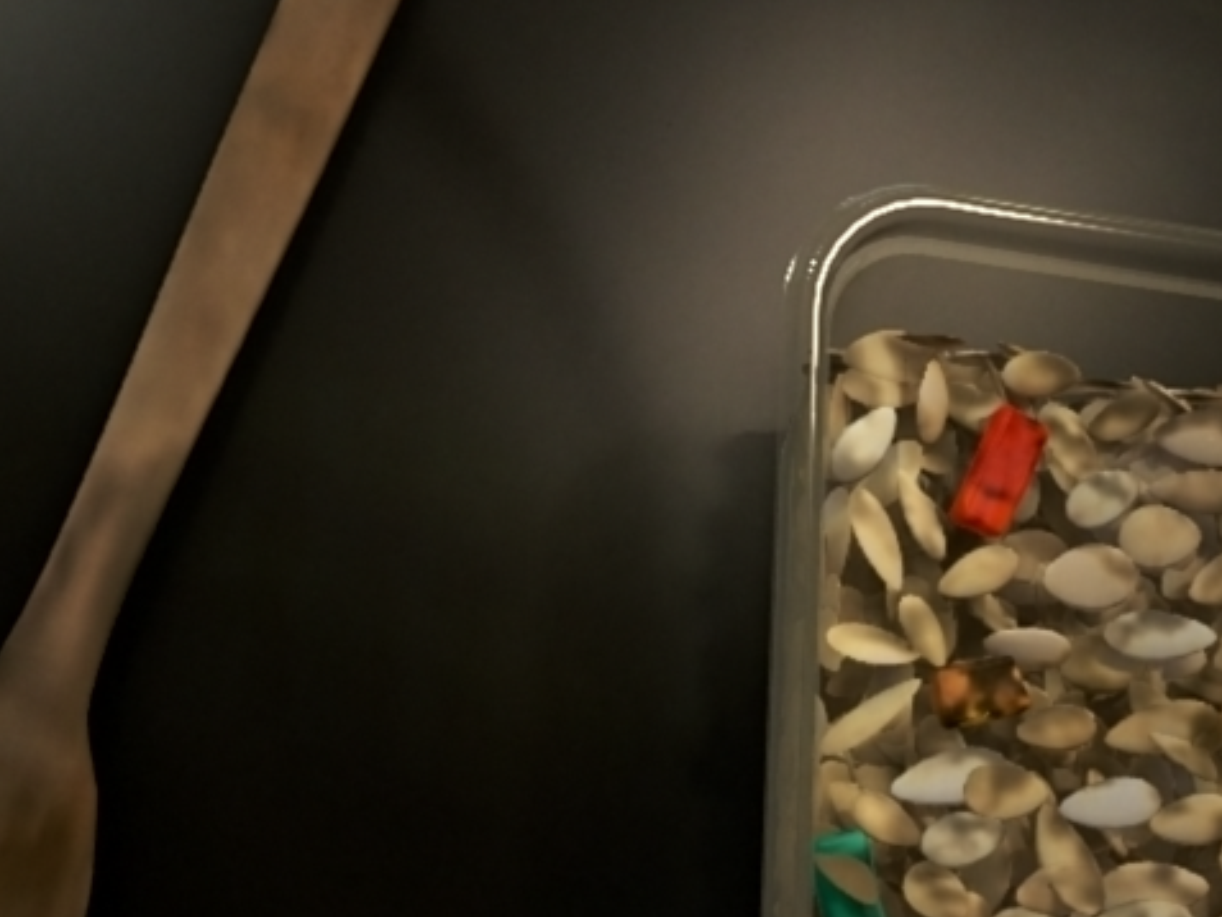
Planning a pinch grasp on the small orange block seen at [990, 690]: how wide is it (cm)? Reply in plain English.
Edge to edge, the small orange block seen at [990, 690] spans 1 centimetre.
Along whichever side is longest, how long is the small orange block seen at [990, 690] (cm)? Reply in plain English.
Physically, the small orange block seen at [990, 690] is about 2 centimetres in length.
Estimate depth: the small orange block seen at [990, 690]. [cm] Reply in plain English.
From the lens, the small orange block seen at [990, 690] is about 33 centimetres away.
